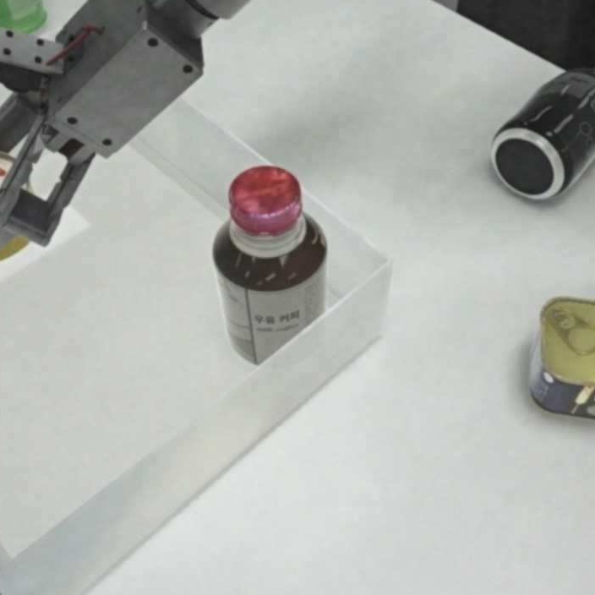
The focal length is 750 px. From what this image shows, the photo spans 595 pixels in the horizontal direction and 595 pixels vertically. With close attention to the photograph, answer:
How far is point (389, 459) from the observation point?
0.447 m

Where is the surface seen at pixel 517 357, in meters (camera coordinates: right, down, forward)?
(0.142, 0.038, 0.486)

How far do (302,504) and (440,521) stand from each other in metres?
0.078

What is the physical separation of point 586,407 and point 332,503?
15.9 centimetres

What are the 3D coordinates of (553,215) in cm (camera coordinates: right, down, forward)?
(19.0, -6.0, 55.8)

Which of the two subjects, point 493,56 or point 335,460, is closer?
point 335,460

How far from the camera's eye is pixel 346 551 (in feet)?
1.364

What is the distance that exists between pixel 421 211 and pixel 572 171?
4.30 inches

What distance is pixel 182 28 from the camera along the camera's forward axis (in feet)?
1.277

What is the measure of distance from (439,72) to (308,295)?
1.089ft

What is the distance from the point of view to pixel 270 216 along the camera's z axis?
0.380 metres

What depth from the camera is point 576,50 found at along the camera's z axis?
89.9 centimetres

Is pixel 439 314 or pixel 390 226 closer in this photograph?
pixel 439 314

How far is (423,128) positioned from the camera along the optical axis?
61.9cm

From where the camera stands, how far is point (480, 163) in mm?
592

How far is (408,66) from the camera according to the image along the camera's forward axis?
0.667 meters
